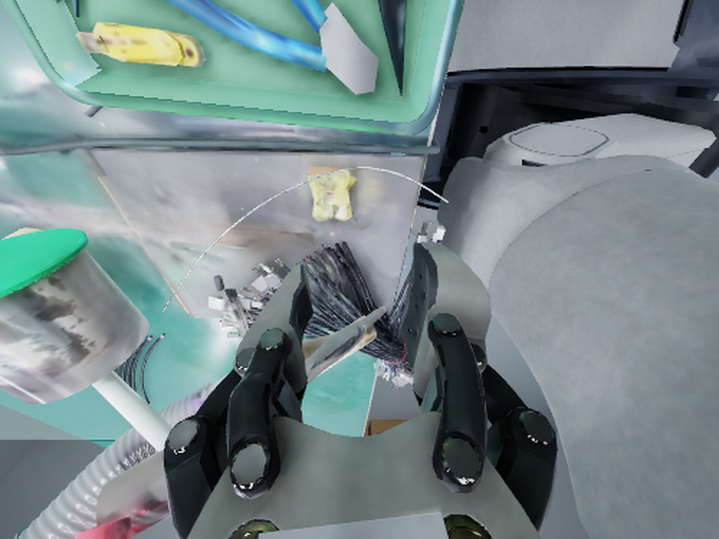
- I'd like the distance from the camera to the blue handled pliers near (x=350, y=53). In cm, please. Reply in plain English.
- The camera sees the blue handled pliers near (x=350, y=53) at a depth of 14.4 cm.
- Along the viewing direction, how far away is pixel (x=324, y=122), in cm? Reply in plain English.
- The distance between the lens and pixel (x=324, y=122) is 15.7 cm.
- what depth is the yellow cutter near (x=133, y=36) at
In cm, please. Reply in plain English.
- Seen from the camera, the yellow cutter near (x=133, y=36) lies at a depth of 13.8 cm.
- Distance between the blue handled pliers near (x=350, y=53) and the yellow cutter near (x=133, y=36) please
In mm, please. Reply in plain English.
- A string stretched from the blue handled pliers near (x=350, y=53) to the yellow cutter near (x=133, y=36) would measure 118 mm.
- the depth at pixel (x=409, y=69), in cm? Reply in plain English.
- Seen from the camera, pixel (x=409, y=69) lies at a depth of 15.8 cm.
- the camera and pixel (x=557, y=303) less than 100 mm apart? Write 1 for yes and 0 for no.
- 0
